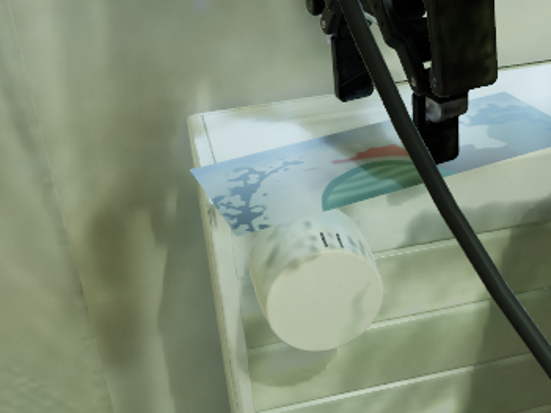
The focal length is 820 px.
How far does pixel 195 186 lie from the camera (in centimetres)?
53.7

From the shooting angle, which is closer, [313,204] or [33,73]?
[313,204]

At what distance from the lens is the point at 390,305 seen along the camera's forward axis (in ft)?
1.483

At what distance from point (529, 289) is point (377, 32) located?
18.3cm

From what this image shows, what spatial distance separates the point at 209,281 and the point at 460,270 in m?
0.195

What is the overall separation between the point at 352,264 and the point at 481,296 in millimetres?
119

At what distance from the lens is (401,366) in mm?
475

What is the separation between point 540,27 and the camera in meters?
0.526

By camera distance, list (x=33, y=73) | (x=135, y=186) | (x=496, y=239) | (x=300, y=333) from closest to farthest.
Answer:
(x=300, y=333)
(x=496, y=239)
(x=33, y=73)
(x=135, y=186)

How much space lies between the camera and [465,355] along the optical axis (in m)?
0.481

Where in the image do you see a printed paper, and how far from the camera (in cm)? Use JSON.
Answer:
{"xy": [375, 149], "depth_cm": 43.7}

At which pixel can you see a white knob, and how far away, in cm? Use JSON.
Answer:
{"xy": [300, 292], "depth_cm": 38.0}

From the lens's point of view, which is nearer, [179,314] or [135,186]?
[135,186]

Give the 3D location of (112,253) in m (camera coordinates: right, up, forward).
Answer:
(-0.107, -0.031, 0.550)

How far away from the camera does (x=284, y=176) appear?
0.420 m

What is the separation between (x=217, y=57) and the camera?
0.497 metres

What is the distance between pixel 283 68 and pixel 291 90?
0.052 feet

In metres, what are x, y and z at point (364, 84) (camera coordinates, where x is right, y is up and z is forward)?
(0.051, 0.069, 0.456)

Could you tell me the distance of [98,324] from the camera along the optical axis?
575mm
